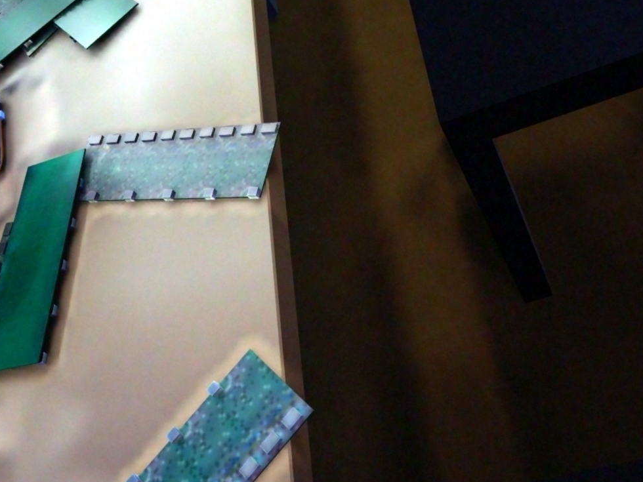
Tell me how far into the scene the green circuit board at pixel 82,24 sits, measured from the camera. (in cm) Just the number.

48.7

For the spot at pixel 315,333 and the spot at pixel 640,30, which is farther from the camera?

spot at pixel 315,333

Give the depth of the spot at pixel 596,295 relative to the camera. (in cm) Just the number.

104.4

